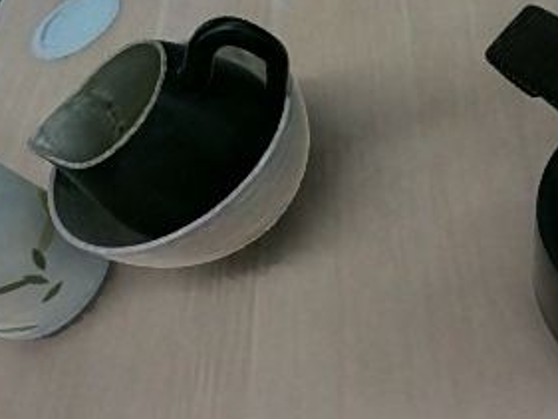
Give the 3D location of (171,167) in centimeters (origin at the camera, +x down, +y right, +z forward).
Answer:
(-1.7, -3.7, 23.9)

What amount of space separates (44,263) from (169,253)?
0.085 m

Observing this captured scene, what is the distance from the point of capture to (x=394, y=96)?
296mm

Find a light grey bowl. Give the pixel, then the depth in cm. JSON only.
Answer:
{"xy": [239, 229], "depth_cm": 24.5}

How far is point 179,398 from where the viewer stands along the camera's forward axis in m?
0.272

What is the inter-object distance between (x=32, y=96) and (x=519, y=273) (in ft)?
1.227

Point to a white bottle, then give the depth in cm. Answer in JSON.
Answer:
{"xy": [12, 290], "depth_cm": 29.8}

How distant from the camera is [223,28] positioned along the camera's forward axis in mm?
214

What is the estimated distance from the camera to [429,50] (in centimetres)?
30.0

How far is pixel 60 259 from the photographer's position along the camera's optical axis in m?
0.308

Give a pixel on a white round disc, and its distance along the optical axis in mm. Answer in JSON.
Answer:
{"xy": [92, 14], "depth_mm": 485}

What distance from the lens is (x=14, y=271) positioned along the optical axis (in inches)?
11.58

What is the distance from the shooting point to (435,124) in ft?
0.896

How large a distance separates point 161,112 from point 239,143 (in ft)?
0.101

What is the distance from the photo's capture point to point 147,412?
10.90 inches

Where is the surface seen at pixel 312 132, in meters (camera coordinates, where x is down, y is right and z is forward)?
(-0.043, 0.021, 0.312)
